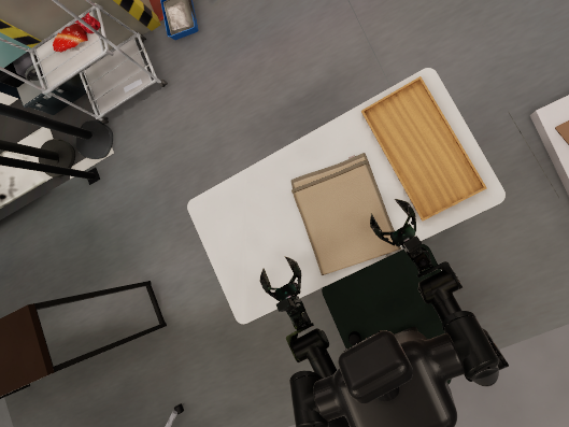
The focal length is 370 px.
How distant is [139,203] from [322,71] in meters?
1.562

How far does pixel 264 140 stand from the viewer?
2.474 metres

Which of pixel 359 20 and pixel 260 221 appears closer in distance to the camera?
pixel 260 221

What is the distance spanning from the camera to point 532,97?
2.020 m

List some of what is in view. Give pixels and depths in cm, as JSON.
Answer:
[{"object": "wooden tray", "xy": [407, 125], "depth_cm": 144.7}, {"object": "rack", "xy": [94, 54], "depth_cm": 231.0}, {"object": "folded tan cloth", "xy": [331, 193], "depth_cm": 151.9}]

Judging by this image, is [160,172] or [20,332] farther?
[160,172]

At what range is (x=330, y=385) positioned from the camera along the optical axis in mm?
962

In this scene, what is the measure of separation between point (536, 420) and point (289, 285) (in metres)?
1.689

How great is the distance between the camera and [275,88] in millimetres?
2465

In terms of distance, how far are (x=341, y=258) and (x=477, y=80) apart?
1440 mm

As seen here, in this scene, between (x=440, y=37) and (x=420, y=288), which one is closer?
(x=420, y=288)

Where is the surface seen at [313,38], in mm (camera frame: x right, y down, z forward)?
(189, -1130, 2406)

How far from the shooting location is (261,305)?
1.593 m

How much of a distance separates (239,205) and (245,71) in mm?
1285

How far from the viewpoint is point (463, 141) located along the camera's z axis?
54.89 inches

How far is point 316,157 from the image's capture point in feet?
5.090

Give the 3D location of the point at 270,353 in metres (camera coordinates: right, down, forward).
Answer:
(-0.087, 0.893, 2.399)

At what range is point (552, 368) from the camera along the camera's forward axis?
193.9cm
